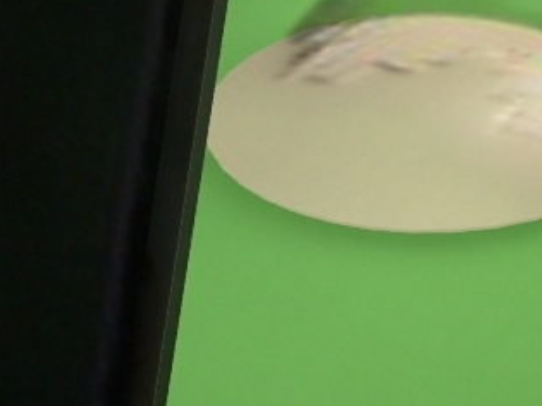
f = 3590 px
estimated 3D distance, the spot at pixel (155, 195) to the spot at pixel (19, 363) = 2 cm.
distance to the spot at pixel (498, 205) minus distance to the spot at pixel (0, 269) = 18 cm.
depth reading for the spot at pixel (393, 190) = 47 cm.
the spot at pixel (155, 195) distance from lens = 28 cm.
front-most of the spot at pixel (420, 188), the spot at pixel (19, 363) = The spot at pixel (19, 363).
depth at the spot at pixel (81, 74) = 29 cm.
